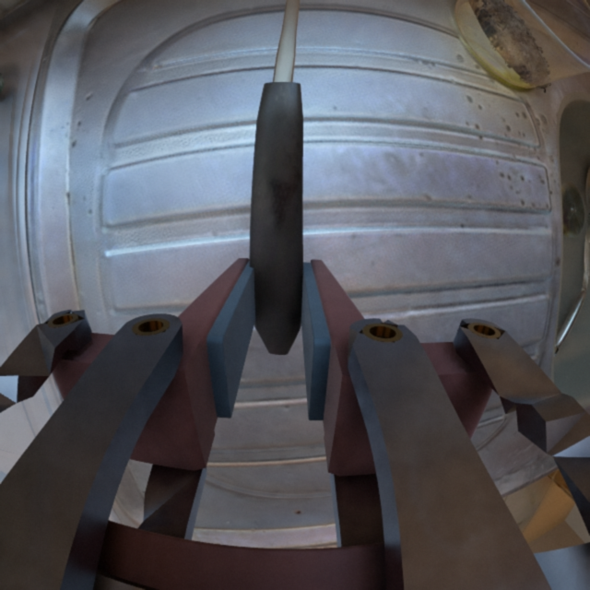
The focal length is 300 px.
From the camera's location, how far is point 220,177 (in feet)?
0.529

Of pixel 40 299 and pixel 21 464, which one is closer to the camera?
pixel 21 464

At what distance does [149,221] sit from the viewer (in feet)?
0.536

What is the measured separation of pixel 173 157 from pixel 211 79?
55mm

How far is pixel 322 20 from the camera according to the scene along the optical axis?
0.143 meters

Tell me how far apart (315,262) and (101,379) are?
0.273ft

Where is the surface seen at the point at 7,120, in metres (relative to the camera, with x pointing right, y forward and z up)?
(-0.245, 0.142, 0.149)

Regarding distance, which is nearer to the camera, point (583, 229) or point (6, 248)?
point (6, 248)

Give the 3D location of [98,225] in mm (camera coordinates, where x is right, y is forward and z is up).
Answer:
(-126, 162, 45)

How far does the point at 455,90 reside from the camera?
0.513 feet

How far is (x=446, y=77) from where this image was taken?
15.5 cm

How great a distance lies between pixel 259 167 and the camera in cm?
8.4

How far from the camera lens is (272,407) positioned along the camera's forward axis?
7.46 inches

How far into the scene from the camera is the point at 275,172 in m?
0.083

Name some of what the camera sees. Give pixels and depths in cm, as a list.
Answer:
- black handled spoon [280,277]: 9.7 cm

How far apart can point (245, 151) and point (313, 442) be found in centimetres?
19.6

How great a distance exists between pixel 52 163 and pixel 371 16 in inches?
9.61

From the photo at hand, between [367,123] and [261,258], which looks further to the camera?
[367,123]
